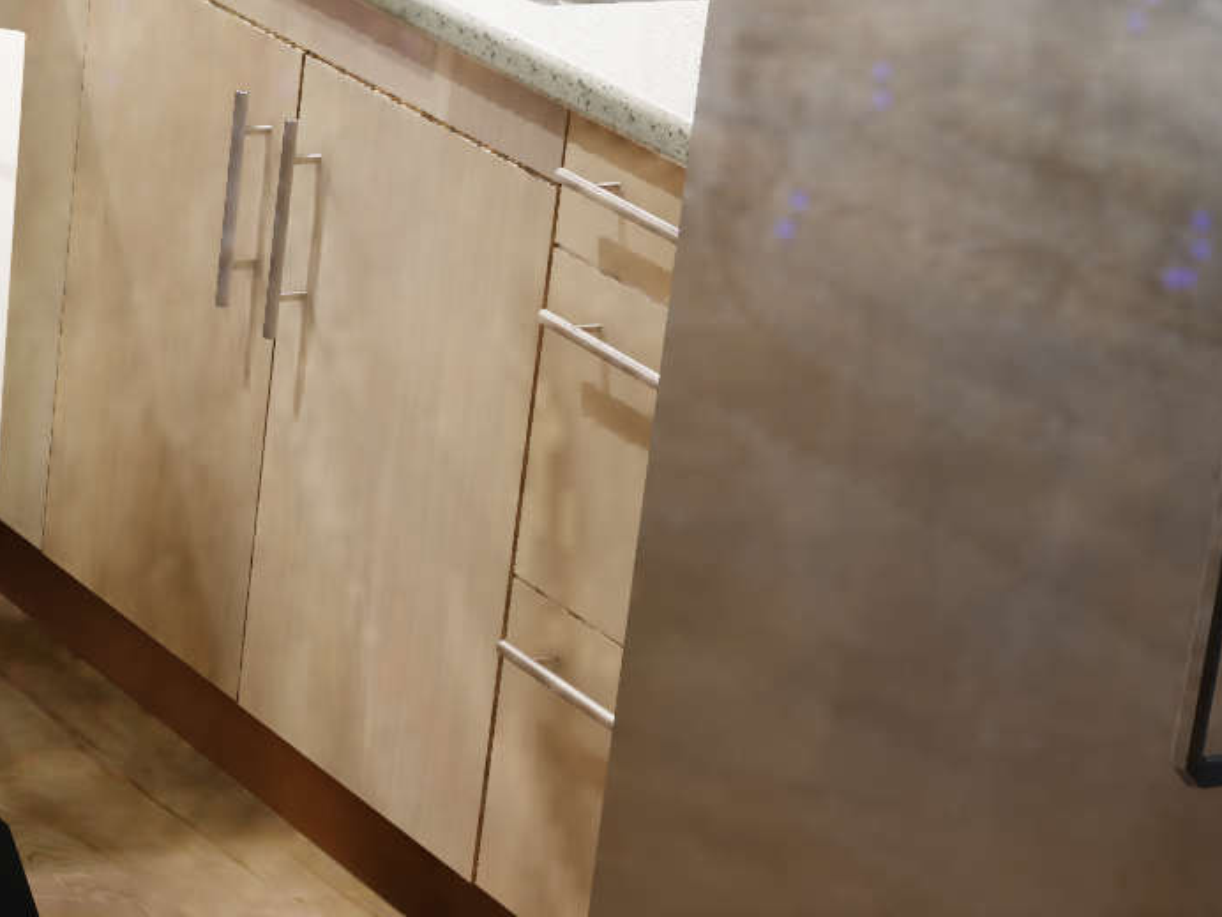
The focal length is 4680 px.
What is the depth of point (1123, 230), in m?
3.118
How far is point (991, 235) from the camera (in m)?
3.234
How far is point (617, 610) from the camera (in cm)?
387.4
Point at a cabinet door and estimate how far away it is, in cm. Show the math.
Pixel: (421, 442)
Edge pixels: (354, 793), (429, 114)
Apparent size = √((429 - 354)² + (793 - 114)²) = 683 px
Real size ≈ 63.6 cm
Depth = focal length × real size / apparent size = 4680 × 63.6 / 683 = 435.8 cm
